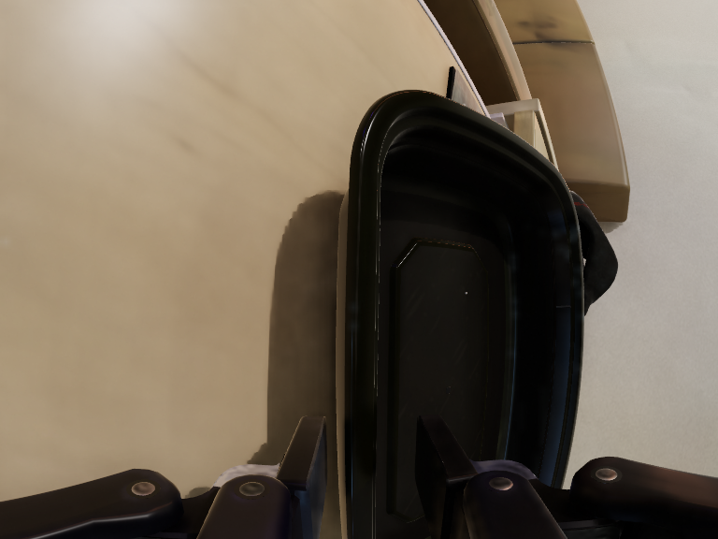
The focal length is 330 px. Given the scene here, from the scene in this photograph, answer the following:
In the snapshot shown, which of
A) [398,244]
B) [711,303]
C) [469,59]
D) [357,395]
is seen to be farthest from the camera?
[711,303]

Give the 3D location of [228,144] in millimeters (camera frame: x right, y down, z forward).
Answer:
(-37, -36, 85)

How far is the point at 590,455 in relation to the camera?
47.1cm

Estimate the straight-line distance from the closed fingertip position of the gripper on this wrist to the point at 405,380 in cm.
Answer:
4.7

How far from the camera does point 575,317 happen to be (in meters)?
0.15

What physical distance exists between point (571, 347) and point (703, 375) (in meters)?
0.63

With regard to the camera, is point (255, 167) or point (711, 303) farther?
point (711, 303)

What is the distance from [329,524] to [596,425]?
639mm

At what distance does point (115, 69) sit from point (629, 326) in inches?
31.50

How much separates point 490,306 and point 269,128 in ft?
0.46

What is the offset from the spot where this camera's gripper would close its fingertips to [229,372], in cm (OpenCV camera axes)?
(-4.1, -2.0, 0.3)

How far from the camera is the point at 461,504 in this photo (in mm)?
45

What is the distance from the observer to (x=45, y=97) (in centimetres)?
4.4

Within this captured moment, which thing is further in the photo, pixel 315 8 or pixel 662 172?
pixel 662 172

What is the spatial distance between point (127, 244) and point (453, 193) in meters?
0.14

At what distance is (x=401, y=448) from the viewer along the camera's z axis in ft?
0.42

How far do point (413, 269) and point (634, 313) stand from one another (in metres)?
0.69

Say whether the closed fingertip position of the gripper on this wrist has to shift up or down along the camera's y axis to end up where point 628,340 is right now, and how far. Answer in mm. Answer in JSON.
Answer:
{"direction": "down", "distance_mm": 95}

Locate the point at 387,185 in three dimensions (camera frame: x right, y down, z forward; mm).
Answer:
(12, -35, 135)

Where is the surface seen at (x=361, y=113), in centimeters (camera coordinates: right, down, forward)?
(0.1, -6.5, 12.8)

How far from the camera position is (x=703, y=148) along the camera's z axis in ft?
1.61

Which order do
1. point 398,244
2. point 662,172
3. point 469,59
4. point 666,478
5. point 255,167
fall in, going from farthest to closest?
1. point 662,172
2. point 469,59
3. point 398,244
4. point 255,167
5. point 666,478

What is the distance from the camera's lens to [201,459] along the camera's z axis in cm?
8.0

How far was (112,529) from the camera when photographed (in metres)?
0.03

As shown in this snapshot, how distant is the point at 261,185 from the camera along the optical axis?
95 mm

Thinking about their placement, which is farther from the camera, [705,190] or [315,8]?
[705,190]

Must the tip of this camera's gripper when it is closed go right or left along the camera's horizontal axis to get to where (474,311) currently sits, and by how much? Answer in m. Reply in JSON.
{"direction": "right", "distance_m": 0.054}
